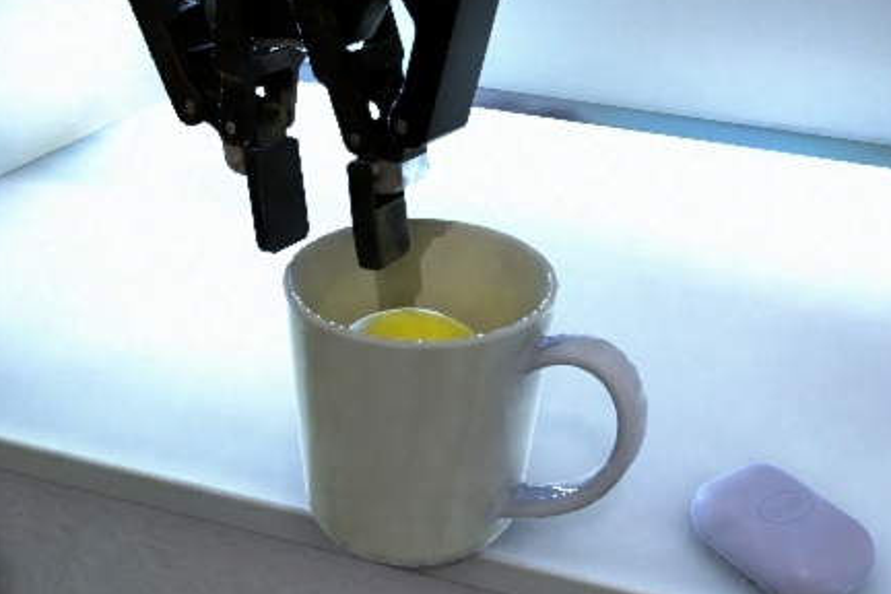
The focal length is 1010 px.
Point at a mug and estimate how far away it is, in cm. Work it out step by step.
Position in the image: (388, 421)
Edges: (296, 406), (634, 366)
Apparent span = √((634 − 296)² + (406 − 366)²) = 340 px
Physical span ≈ 11.1 cm
Distance from the camera = focal length × physical span ÷ apparent span = 1010 × 11.1 ÷ 340 = 33.0 cm
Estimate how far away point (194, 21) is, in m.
0.358
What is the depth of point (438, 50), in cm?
28.9
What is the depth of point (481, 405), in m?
0.316
